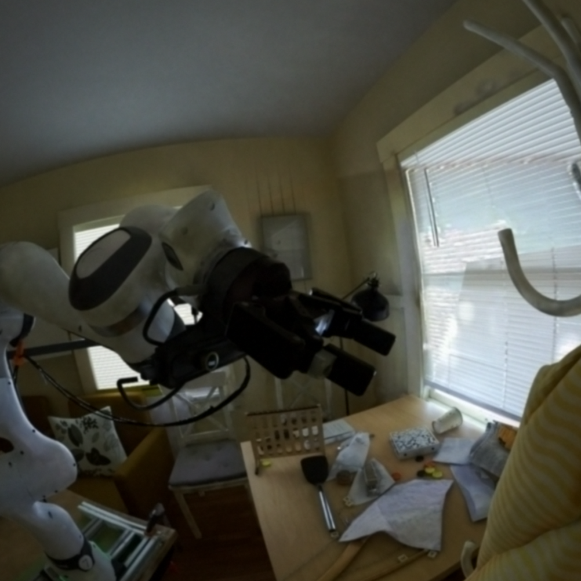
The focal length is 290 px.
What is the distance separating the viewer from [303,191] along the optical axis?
1.94 meters

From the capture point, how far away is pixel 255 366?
1868 millimetres

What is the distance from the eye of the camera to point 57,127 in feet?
3.43

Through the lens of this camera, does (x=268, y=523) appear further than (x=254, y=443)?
No

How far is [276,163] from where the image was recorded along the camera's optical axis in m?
1.88

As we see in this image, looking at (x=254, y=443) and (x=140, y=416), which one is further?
(x=140, y=416)

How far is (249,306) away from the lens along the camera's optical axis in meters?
0.20

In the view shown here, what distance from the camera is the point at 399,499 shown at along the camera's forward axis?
62.4 centimetres

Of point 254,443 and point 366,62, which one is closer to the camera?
point 254,443

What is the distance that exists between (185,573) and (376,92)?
2791 mm

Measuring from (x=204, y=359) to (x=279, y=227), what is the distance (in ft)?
5.56

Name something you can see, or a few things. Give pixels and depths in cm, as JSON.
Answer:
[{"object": "chair", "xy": [198, 487], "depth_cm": 120.7}, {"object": "white paper", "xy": [476, 498], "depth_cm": 53.9}, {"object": "wooden hanger", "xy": [350, 552], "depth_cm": 48.4}, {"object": "white coat stand", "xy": [490, 32], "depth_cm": 16.6}, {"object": "floor lamp", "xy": [365, 299], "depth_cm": 125.8}, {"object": "cloth", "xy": [417, 515], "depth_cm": 53.9}]

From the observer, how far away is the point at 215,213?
0.23 m

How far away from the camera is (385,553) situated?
0.47m

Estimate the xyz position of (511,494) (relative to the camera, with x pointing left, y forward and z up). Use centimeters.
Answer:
(-12.5, 9.9, -11.6)

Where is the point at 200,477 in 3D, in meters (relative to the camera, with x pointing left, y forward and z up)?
(0.459, 1.206, -0.951)

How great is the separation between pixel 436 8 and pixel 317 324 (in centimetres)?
135.3

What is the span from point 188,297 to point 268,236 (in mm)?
1641
